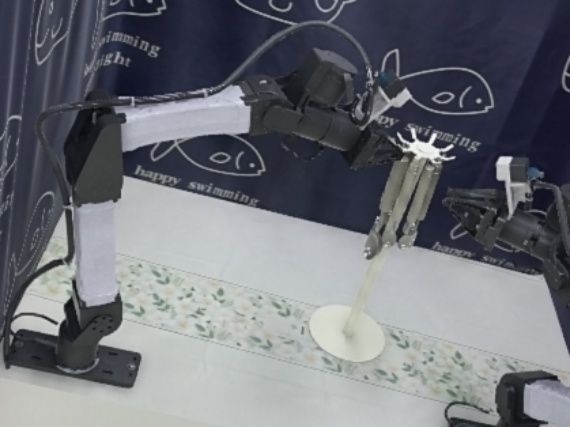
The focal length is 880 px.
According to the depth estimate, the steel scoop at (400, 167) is 139cm from the camera.
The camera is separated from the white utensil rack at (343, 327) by 163cm.
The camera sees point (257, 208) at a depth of 188cm.
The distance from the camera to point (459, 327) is 172cm.
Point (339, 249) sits 183cm from the camera.
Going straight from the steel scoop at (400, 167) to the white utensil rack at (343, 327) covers 38cm.
